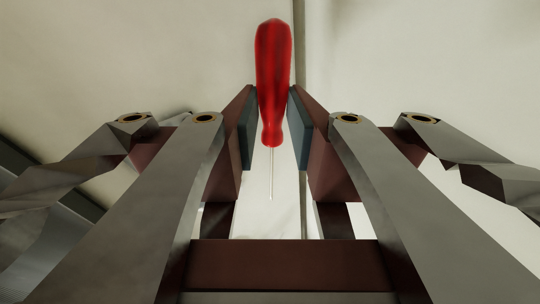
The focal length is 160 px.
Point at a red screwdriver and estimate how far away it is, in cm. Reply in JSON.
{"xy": [270, 37], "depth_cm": 7.4}
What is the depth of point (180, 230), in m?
0.02
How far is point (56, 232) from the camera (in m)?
0.12
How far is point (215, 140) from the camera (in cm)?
3.3
